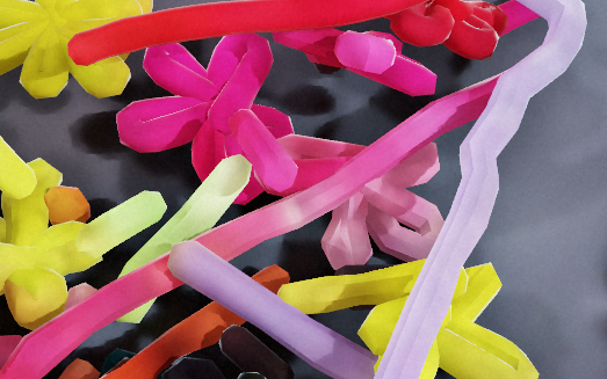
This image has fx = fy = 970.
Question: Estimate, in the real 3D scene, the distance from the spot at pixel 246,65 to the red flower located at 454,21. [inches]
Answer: 1.8 inches.

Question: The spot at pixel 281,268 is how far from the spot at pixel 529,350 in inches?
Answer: 2.0 inches.

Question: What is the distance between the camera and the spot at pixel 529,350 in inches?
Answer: 7.3 inches.

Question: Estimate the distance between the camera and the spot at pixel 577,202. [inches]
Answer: 8.1 inches.

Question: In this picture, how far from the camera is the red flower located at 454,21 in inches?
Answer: 8.2 inches.

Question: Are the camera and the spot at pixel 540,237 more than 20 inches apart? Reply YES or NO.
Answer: NO.

